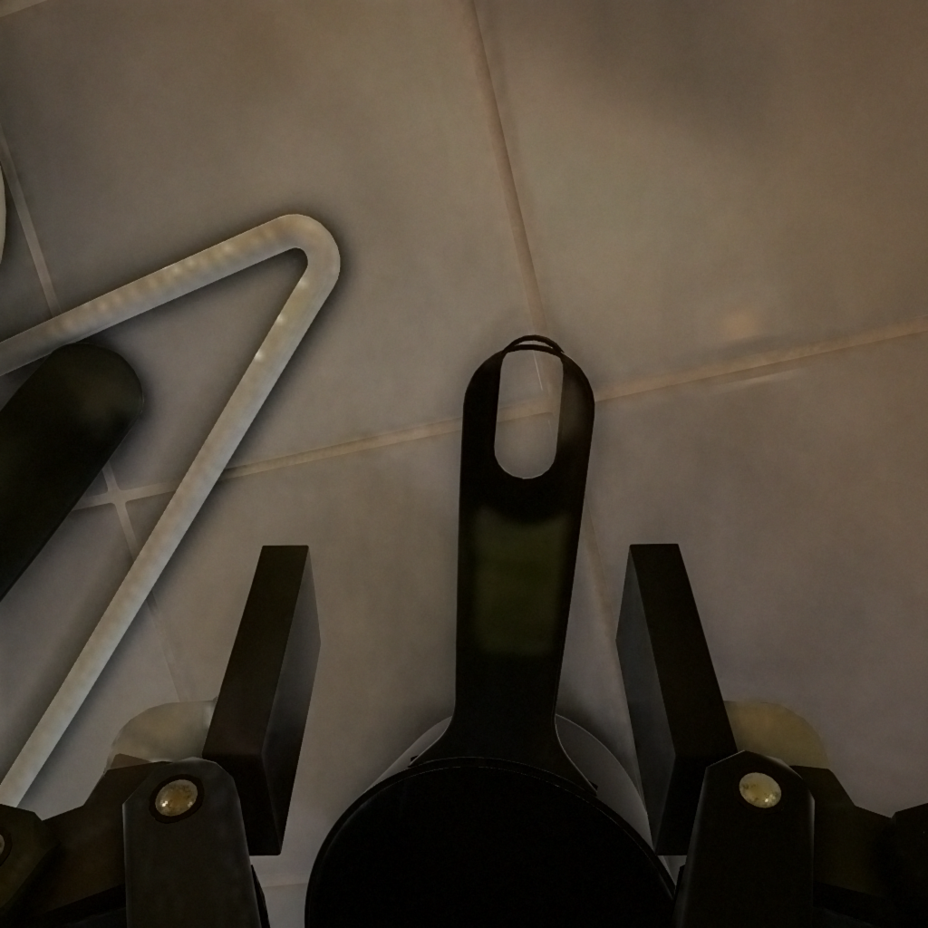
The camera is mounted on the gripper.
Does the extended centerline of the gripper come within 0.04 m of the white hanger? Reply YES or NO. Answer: NO.
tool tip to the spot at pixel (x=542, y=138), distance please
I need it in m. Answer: 0.097 m.
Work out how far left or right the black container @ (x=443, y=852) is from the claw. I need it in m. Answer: Around 0.005 m left.
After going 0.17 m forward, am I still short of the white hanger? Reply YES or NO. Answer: NO.
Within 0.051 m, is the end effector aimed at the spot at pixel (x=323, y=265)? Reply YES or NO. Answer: YES.
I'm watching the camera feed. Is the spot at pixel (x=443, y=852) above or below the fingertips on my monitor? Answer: In the photo, the spot at pixel (x=443, y=852) is below the fingertips.
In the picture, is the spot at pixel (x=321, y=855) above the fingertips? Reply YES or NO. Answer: NO.
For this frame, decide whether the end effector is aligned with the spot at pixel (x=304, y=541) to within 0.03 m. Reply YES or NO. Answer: NO.
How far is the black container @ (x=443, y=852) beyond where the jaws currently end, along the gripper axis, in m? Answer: Estimated 0.022 m.
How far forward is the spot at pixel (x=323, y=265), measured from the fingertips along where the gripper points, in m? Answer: 0.077 m from the fingertips.
